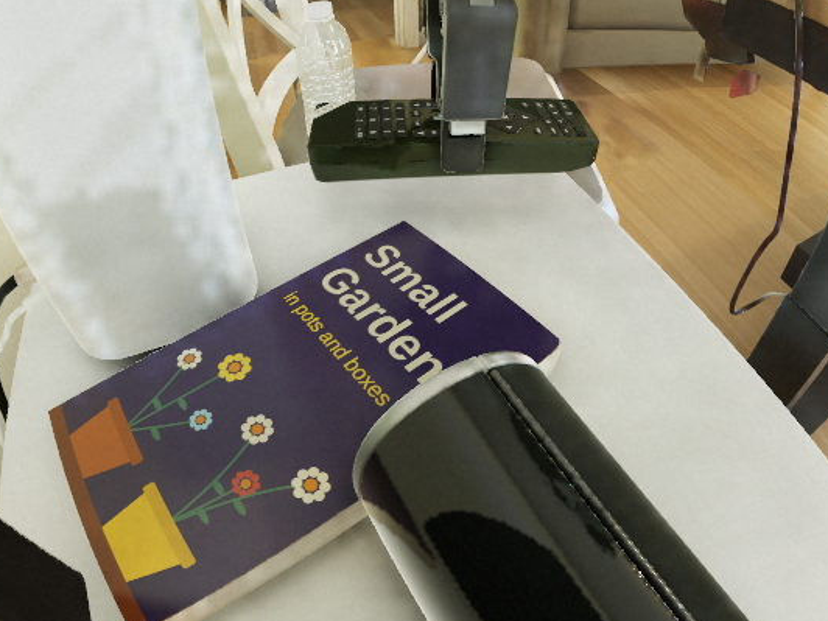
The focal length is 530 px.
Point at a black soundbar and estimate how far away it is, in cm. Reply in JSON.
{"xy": [548, 519], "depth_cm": 10.1}
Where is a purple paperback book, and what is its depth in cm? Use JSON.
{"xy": [184, 445], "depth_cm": 16.5}
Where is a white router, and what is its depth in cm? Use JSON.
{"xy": [47, 58], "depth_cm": 13.1}
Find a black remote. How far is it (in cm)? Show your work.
Position in the image: (357, 143)
Endpoints: (306, 143), (594, 131)
Size in the image = sqrt((594 - 306)^2 + (143 - 131)^2) = 288 px
Physical size ≈ 15.9 cm
Distance = focal length * physical size / size in the image = 530 * 15.9 / 288 = 29.3 cm
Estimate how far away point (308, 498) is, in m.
0.155
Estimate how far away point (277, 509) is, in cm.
15.1
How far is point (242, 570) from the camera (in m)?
0.135
